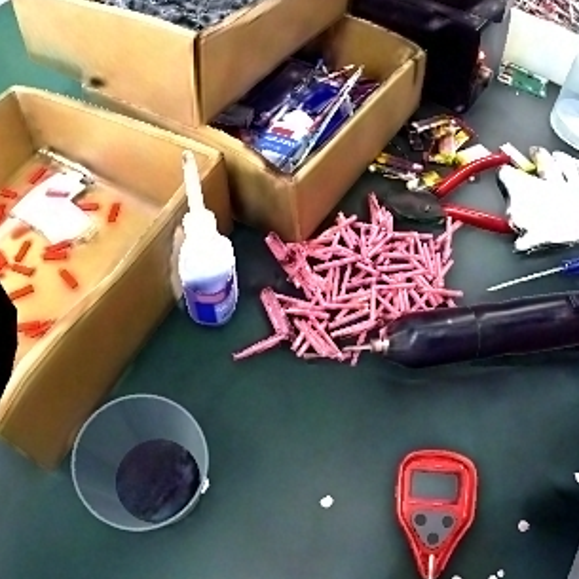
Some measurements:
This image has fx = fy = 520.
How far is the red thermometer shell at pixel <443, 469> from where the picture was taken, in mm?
approximately 263 mm
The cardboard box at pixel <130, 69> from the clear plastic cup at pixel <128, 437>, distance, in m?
approximately 0.226 m
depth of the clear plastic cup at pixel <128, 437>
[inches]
approximately 10.2 in
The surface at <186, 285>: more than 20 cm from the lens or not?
yes
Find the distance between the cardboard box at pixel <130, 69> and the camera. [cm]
approximately 30.8 cm
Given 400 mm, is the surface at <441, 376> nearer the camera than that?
yes
